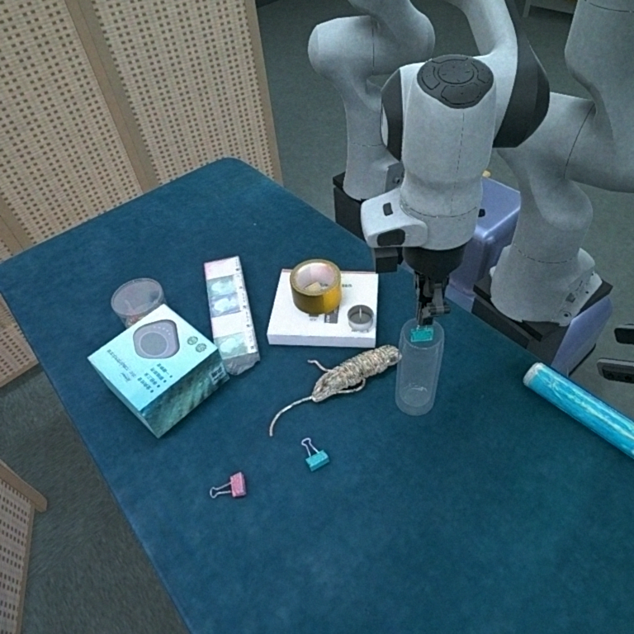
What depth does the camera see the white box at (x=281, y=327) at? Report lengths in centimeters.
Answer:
96 cm.
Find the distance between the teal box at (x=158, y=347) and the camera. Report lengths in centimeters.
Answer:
87 cm.
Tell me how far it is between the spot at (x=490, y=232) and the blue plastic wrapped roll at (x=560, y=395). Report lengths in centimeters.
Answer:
43 cm.
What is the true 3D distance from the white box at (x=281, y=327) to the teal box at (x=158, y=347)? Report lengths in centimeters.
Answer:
23 cm.
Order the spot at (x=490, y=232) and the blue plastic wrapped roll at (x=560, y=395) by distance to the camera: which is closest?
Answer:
The blue plastic wrapped roll at (x=560, y=395).
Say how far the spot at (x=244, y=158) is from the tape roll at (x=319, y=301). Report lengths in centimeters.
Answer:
117 cm.
